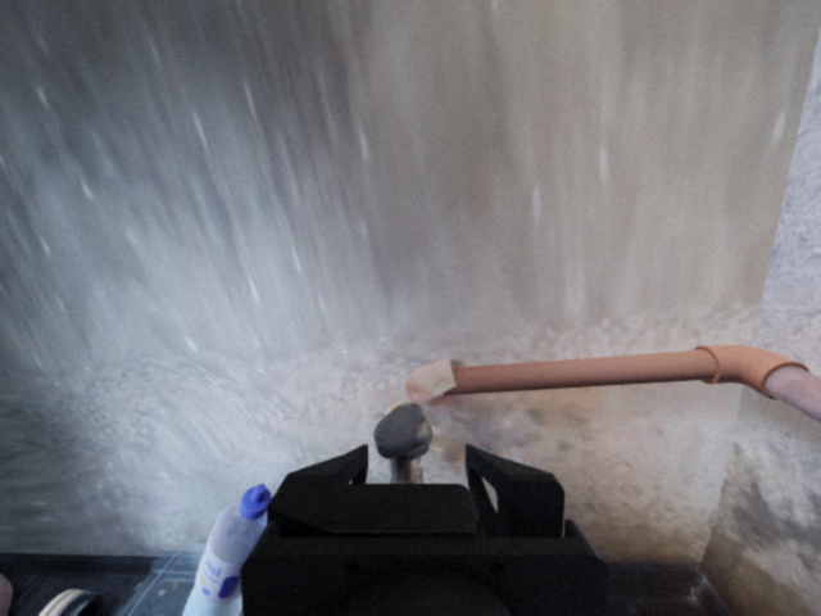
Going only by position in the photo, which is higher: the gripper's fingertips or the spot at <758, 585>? the gripper's fingertips
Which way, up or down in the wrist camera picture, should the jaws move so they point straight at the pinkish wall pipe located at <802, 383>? up
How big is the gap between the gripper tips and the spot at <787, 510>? 31.7 centimeters
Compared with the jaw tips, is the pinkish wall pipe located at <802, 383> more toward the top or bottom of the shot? top
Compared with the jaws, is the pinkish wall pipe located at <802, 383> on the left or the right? right
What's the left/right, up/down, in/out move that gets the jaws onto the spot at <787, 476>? right by 29.9 centimeters, down by 5.1 centimeters, forward by 5.3 centimeters
